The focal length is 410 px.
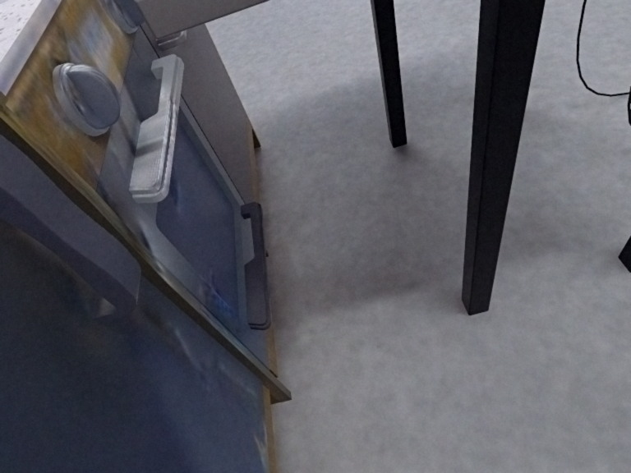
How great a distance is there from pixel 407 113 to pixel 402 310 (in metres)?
0.555

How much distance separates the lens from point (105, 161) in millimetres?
338

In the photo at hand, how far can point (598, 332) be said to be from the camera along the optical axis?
636mm

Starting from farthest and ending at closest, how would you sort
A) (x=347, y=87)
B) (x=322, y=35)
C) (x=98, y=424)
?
(x=322, y=35) → (x=347, y=87) → (x=98, y=424)

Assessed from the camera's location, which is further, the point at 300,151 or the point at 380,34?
the point at 300,151

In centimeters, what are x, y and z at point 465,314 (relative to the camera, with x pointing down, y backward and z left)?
(13.5, -70.5, -25.9)

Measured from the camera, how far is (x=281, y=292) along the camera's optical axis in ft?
2.709

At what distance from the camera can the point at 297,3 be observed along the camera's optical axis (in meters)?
1.599

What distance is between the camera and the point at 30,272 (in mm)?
245

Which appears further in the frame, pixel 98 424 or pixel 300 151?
pixel 300 151

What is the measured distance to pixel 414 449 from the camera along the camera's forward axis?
0.605m

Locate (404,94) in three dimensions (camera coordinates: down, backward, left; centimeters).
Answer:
(-38.2, -110.1, -24.0)

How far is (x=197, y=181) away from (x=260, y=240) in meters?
0.143

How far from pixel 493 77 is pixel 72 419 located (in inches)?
15.54

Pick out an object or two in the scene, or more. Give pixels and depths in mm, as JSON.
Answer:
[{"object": "oven door", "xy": [209, 250], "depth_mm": 548}, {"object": "panel knob", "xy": [100, 92], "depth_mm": 316}]

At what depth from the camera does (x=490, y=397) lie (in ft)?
2.037

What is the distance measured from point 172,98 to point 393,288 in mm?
507

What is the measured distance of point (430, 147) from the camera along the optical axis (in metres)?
0.961
